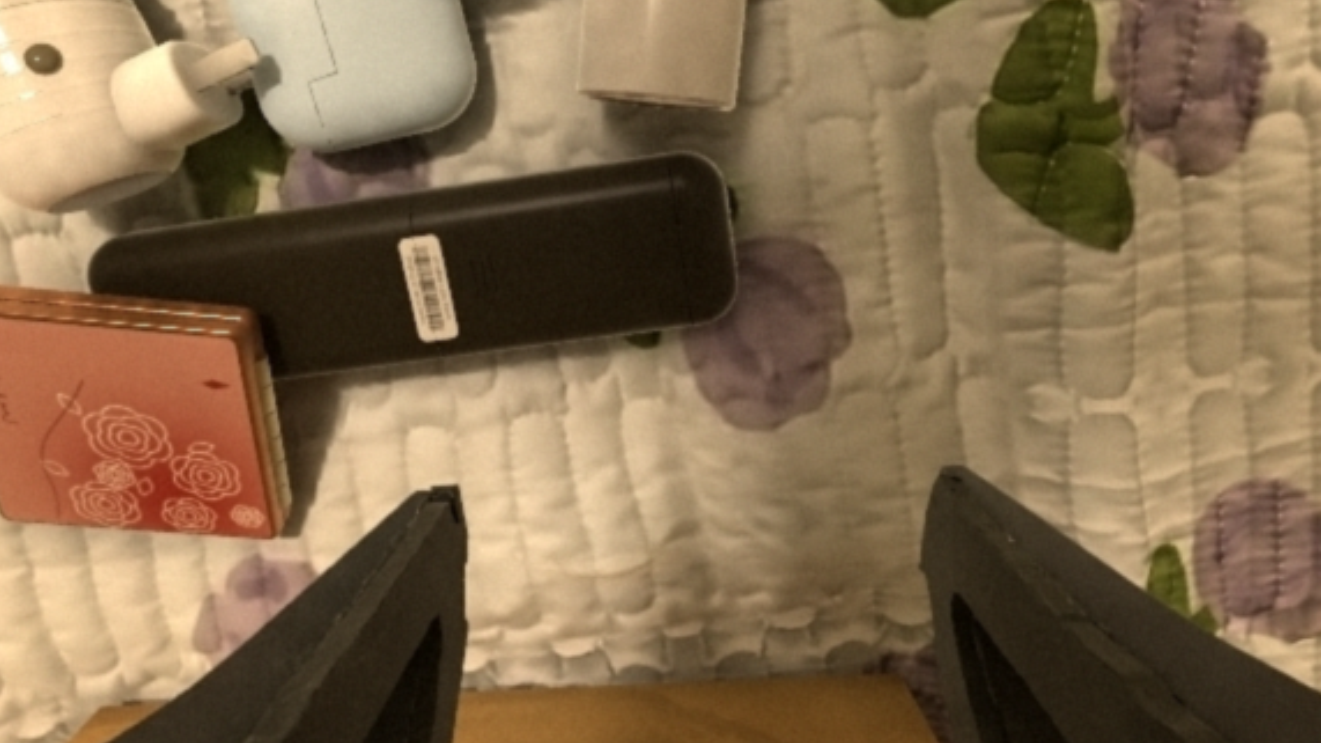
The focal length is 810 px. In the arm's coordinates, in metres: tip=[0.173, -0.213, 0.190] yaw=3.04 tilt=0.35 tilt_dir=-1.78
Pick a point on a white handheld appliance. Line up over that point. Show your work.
White handheld appliance: at (75, 65)
Where the gripper would land: (664, 327)
Gap right in the picture: about -0.120 m
Gap up in the picture: about 0.065 m
Picture right, in the arm's axes = (cos(yaw), sin(yaw)) = (cos(3.04), sin(3.04)) = (-0.995, 0.101)
Picture up, in the arm's axes = (-sin(yaw), cos(yaw)) = (-0.101, -0.995)
Move = gap right * picture right + gap up * picture up = -0.120 * (-0.995, 0.101) + 0.065 * (-0.101, -0.995) = (0.113, -0.077) m
Target = tip + move = (0.173, -0.213) + (0.113, -0.077) = (0.286, -0.290) m
Length of the move = sqrt(0.113^2 + (-0.077)^2) = 0.137 m
Lined up before moving (within 0.02 m)? 0.137 >= 0.02, so no
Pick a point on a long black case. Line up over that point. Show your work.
Long black case: at (369, 265)
Where the gripper would land: (664, 327)
Gap right in the picture: about -0.067 m
Gap up in the picture: about 0.018 m
Picture right, in the arm's axes = (cos(yaw), sin(yaw)) = (cos(3.04), sin(3.04)) = (-0.995, 0.101)
Picture up, in the arm's axes = (-sin(yaw), cos(yaw)) = (-0.101, -0.995)
Move = gap right * picture right + gap up * picture up = -0.067 * (-0.995, 0.101) + 0.018 * (-0.101, -0.995) = (0.065, -0.025) m
Target = tip + move = (0.173, -0.213) + (0.065, -0.025) = (0.238, -0.238) m
Length of the move = sqrt(0.065^2 + (-0.025)^2) = 0.070 m
Lined up before moving (within 0.02 m)? 0.070 >= 0.02, so no
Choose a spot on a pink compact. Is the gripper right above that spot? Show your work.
Pink compact: at (181, 443)
Where the gripper would land: (664, 327)
Gap right in the picture: about -0.116 m
Gap up in the picture: about -0.023 m
Picture right, in the arm's axes = (cos(yaw), sin(yaw)) = (cos(3.04), sin(3.04)) = (-0.995, 0.101)
Picture up, in the arm's axes = (-sin(yaw), cos(yaw)) = (-0.101, -0.995)
Move = gap right * picture right + gap up * picture up = -0.116 * (-0.995, 0.101) + (-0.023) * (-0.101, -0.995) = (0.118, 0.011) m
Target = tip + move = (0.173, -0.213) + (0.118, 0.011) = (0.291, -0.202) m
Length of the move = sqrt(0.118^2 + 0.011^2) = 0.119 m
Lined up (within 0.02 m)? 0.119 >= 0.02, so no
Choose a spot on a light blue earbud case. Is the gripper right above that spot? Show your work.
Light blue earbud case: at (389, 65)
Where the gripper would land: (664, 327)
Gap right in the picture: about -0.060 m
Gap up in the picture: about 0.063 m
Picture right, in the arm's axes = (cos(yaw), sin(yaw)) = (cos(3.04), sin(3.04)) = (-0.995, 0.101)
Picture up, in the arm's axes = (-sin(yaw), cos(yaw)) = (-0.101, -0.995)
Move = gap right * picture right + gap up * picture up = -0.060 * (-0.995, 0.101) + 0.063 * (-0.101, -0.995) = (0.053, -0.069) m
Target = tip + move = (0.173, -0.213) + (0.053, -0.069) = (0.226, -0.282) m
Length of the move = sqrt(0.053^2 + (-0.069)^2) = 0.087 m
Lined up (within 0.02 m)? 0.087 >= 0.02, so no
